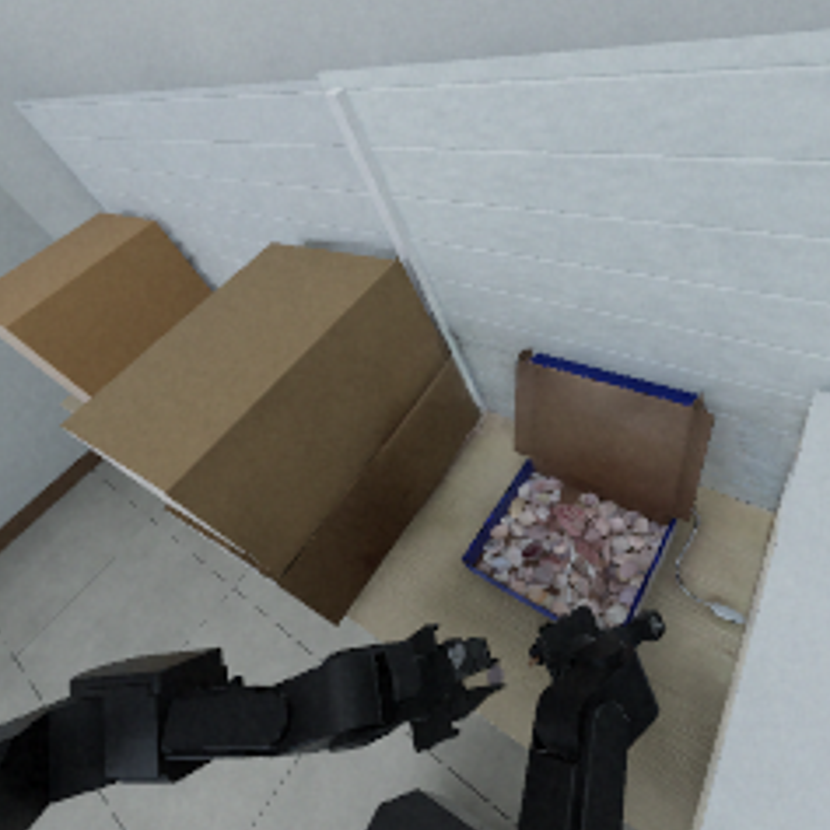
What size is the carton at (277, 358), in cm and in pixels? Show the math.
Real size ≈ 44.3 cm
Edges: (169, 503), (356, 255)
Size in the image = √((356 - 169)² + (503 - 255)²) = 311 px
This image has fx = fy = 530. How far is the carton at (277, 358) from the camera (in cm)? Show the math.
Distance = focal length · real size / size in the image = 530 · 44.3 / 311 = 75.5 cm
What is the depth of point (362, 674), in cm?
47.4
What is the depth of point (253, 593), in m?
1.809
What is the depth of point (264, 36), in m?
0.667
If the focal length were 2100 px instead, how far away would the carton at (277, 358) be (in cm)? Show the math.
Distance = focal length · real size / size in the image = 2100 · 44.3 / 311 = 299.1 cm
